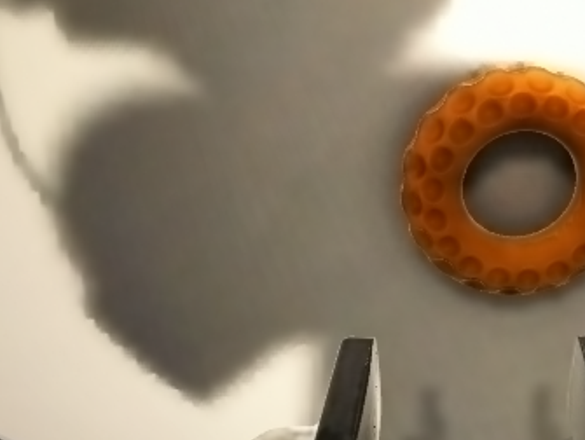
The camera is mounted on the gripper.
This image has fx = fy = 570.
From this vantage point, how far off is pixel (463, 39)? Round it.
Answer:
0.19 m
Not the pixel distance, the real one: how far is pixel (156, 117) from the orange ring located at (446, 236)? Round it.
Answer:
0.12 m
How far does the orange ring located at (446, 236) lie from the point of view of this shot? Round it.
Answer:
0.20 m
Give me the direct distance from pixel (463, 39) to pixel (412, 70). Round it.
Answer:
0.02 m
